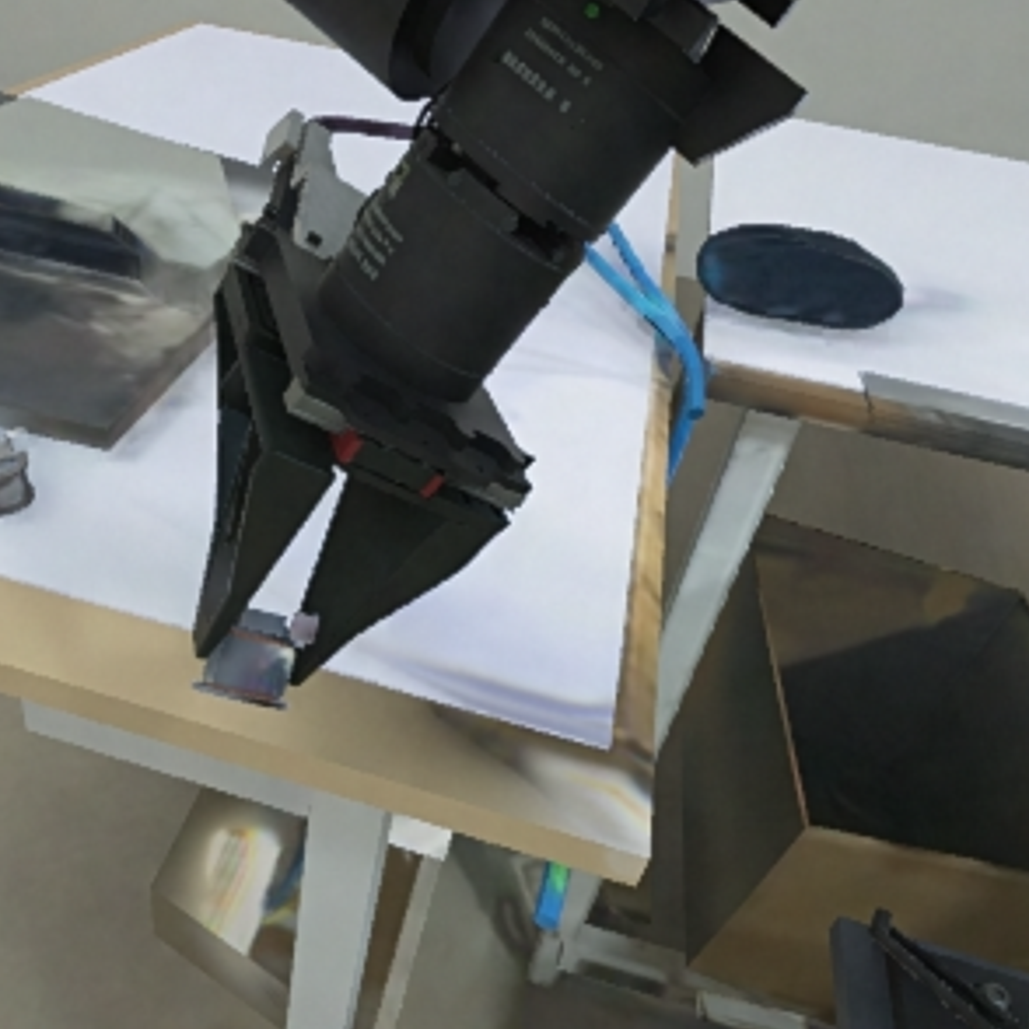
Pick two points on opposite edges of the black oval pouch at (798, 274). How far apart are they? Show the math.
Physical span ≈ 13.4 cm
Endpoints: (696, 259), (902, 291)
Apparent span = √((902 − 696)² + (291 − 259)²) = 208 px
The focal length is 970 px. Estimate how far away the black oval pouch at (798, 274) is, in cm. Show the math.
Depth = focal length × physical span / apparent span = 970 × 13.4 / 208 = 62.5 cm
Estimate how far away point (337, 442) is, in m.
0.258
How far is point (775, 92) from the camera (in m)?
0.231
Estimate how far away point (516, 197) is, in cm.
24.2
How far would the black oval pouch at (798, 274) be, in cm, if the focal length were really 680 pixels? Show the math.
Depth = focal length × physical span / apparent span = 680 × 13.4 / 208 = 43.8 cm
